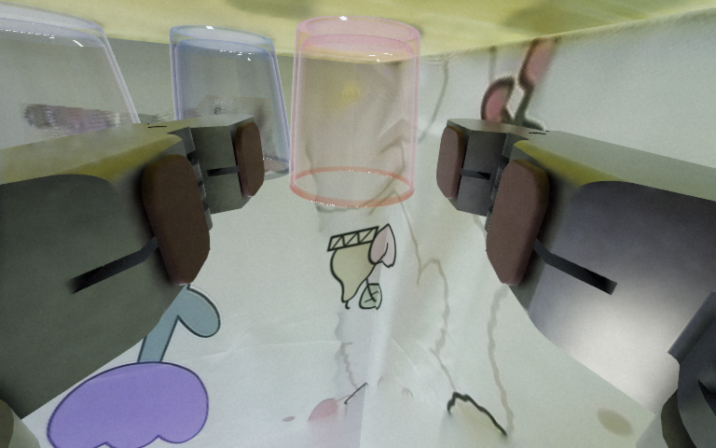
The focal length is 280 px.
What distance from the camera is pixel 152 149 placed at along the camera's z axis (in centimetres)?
6.1

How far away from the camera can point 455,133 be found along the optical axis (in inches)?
4.54

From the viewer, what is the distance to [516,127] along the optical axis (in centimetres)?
11.5

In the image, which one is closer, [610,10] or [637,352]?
[637,352]

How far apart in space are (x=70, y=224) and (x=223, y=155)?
2.63 inches

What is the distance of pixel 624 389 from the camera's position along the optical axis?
0.163ft

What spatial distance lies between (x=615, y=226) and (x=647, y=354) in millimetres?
22

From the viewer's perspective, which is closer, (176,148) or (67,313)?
(67,313)

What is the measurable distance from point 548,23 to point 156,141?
0.16m

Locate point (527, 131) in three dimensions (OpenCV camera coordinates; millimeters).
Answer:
(57, -31, 94)

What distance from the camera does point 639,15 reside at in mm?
104

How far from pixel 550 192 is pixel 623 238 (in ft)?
0.05

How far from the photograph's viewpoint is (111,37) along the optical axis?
0.727ft

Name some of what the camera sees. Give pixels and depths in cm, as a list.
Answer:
- pink cup [330, 113]: 13.6 cm

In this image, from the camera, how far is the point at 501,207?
0.246 ft

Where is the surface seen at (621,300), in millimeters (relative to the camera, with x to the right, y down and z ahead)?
(45, 13, 47)

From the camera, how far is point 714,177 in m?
0.05

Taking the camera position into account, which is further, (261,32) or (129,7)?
(261,32)
